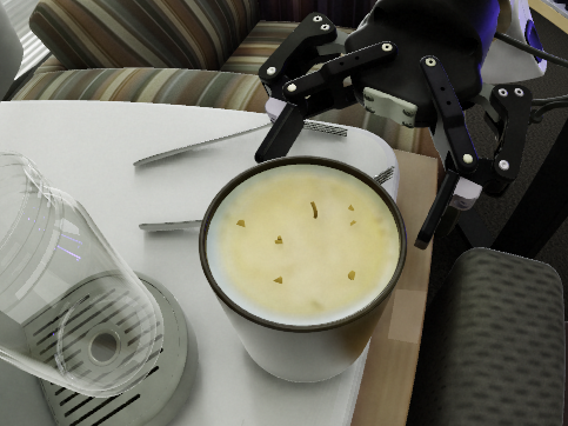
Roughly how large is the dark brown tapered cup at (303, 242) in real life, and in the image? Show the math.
Actual span ≈ 10.2 cm
Opposite edges: (249, 352), (344, 162)
Span in the image = √((344 − 249)² + (352 − 162)²) = 212 px
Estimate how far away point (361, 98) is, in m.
0.201
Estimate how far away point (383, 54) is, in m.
0.187
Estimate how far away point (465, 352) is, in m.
0.298
